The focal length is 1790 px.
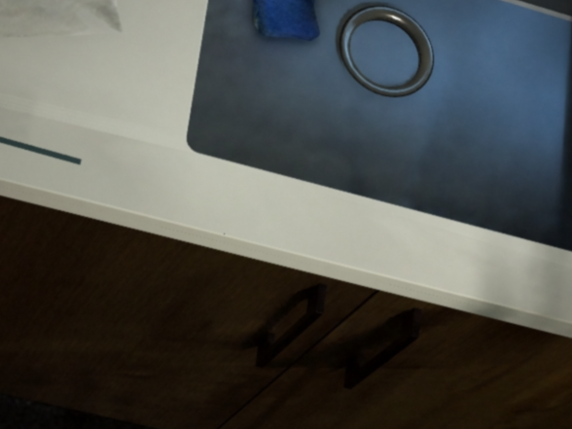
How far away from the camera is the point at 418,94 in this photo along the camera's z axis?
209.8 centimetres

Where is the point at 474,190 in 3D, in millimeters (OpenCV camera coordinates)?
(218, -28, 2077)

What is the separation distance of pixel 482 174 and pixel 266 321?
0.318 m

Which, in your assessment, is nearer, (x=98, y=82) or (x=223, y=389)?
(x=98, y=82)

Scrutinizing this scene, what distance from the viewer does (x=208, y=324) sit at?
6.619 ft

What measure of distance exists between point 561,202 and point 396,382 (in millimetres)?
288

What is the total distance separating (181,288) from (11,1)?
37.8cm

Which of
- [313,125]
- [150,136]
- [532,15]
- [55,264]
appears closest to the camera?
[150,136]

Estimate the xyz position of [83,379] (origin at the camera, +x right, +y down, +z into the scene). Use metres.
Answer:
(-0.255, 0.208, 2.254)

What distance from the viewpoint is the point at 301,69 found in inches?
80.93

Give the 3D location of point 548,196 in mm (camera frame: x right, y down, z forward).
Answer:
(308, -21, 2109)

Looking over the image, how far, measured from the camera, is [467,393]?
211.5 centimetres

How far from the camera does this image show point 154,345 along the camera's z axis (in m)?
2.106

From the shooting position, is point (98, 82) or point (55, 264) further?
point (55, 264)

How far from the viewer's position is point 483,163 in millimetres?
2095

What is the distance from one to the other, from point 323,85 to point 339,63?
0.119 ft

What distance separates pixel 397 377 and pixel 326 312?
0.656ft

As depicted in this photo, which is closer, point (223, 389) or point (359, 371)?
point (359, 371)

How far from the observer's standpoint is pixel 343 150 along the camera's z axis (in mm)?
2037

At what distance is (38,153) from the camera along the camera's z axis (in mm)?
1612

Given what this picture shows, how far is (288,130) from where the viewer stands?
79.57 inches

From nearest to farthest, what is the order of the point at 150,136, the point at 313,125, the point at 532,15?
the point at 150,136, the point at 313,125, the point at 532,15

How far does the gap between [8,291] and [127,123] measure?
35.5 cm
